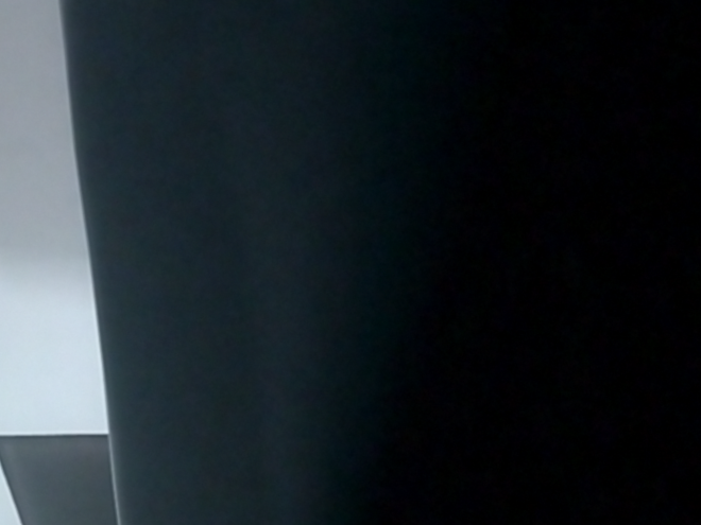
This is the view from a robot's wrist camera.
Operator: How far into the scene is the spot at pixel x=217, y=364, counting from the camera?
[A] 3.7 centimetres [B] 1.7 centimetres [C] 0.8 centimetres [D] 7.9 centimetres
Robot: [D]
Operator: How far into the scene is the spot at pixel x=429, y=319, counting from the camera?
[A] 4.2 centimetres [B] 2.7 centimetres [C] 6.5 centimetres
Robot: [C]
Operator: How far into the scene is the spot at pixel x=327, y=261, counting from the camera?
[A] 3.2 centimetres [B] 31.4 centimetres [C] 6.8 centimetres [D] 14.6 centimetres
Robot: [C]
